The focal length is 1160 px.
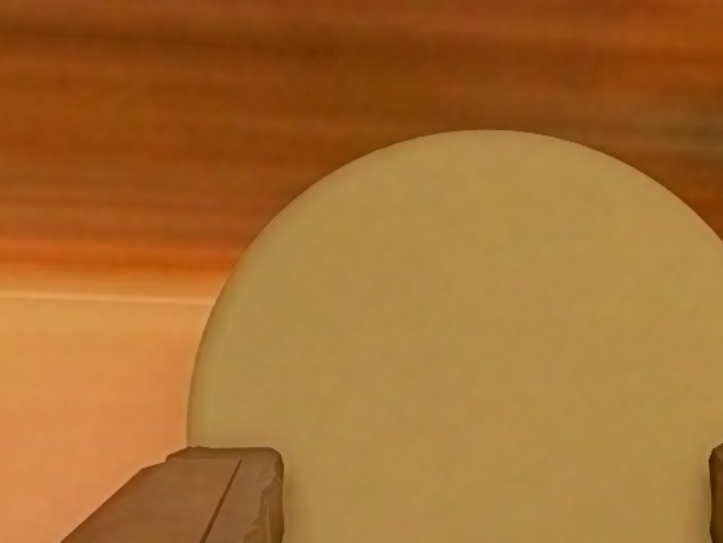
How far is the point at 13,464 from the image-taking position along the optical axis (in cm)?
26.0

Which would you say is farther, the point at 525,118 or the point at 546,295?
the point at 525,118

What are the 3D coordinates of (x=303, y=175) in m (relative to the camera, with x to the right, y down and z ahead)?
(-0.011, -0.018, 0.219)

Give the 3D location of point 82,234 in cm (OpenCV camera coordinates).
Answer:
(-5.9, -0.8, 24.9)

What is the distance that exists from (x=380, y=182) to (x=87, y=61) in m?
0.075

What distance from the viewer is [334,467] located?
0.379 ft

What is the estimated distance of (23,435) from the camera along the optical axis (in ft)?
0.859

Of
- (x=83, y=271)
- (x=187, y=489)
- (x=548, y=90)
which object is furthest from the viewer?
(x=83, y=271)

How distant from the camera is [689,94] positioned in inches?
7.42

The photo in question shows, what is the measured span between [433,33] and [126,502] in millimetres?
92

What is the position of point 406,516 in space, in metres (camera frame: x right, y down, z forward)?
(0.005, 0.024, 0.114)

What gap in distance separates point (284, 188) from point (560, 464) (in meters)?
0.121

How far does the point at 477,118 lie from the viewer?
0.197 m

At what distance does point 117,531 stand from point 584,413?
47mm

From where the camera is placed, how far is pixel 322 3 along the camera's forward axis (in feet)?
0.536

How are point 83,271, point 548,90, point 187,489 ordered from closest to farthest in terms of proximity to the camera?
point 187,489 → point 548,90 → point 83,271

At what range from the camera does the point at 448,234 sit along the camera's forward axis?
12.0cm

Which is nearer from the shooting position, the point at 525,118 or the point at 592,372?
the point at 592,372

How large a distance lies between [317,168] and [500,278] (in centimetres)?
10.2

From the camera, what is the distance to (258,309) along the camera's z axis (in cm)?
11.9

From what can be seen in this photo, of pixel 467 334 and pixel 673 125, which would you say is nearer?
pixel 467 334

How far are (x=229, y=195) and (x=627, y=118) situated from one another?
0.079 meters

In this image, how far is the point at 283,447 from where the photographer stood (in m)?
0.116
